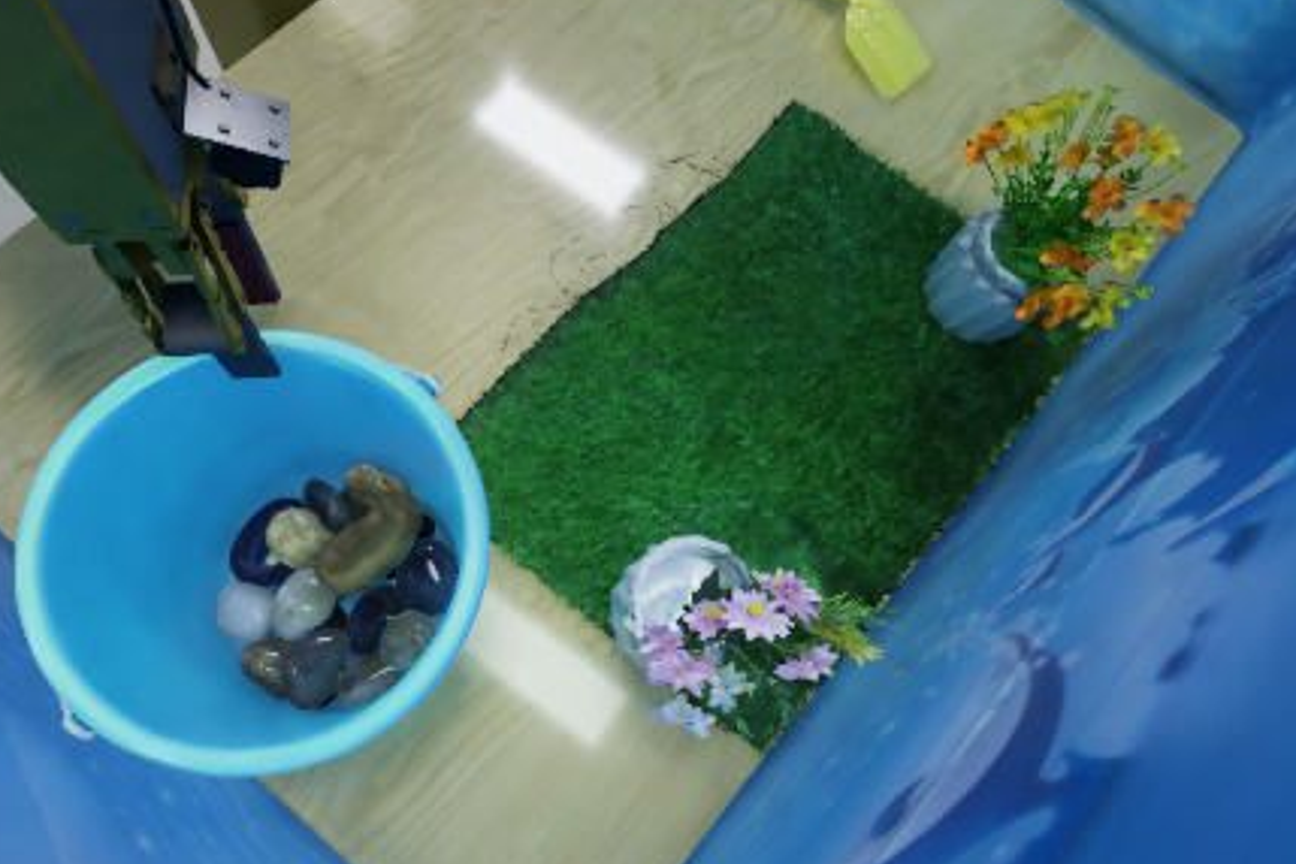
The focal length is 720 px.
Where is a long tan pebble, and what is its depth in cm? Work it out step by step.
Location: (394, 533)
Edge pixels: (329, 589), (416, 501)
Size in pixels = sqrt((416 - 329)^2 + (589 - 501)^2) = 124 px
Actual size: about 7.9 cm
Distance = focal length * actual size / size in pixels = 720 * 7.9 / 124 = 45.9 cm
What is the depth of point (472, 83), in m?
0.617
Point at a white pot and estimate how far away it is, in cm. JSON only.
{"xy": [672, 638], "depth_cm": 39.7}
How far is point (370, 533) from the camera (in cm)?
46.5
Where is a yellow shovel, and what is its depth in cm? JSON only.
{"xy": [901, 61], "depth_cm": 63.9}
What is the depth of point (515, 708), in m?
0.506
